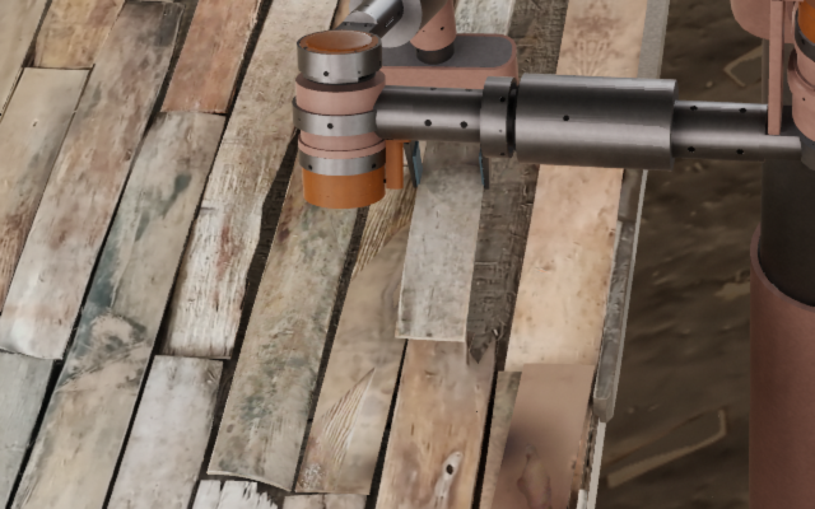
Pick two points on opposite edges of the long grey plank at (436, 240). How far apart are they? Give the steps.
Physical size ≈ 6.5 cm
Endpoints: (408, 237), (476, 245)
Apparent size = √((476 - 408)² + (245 - 237)²) = 68 px
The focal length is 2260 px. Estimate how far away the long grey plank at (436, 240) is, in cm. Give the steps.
Distance = focal length · physical size / apparent size = 2260 · 6.5 / 68 = 216.0 cm
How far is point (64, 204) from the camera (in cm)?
224.8
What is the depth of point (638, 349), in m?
3.257
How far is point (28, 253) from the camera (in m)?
2.206
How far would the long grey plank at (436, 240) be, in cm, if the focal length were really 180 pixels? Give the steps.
Distance = focal length · physical size / apparent size = 180 · 6.5 / 68 = 17.2 cm
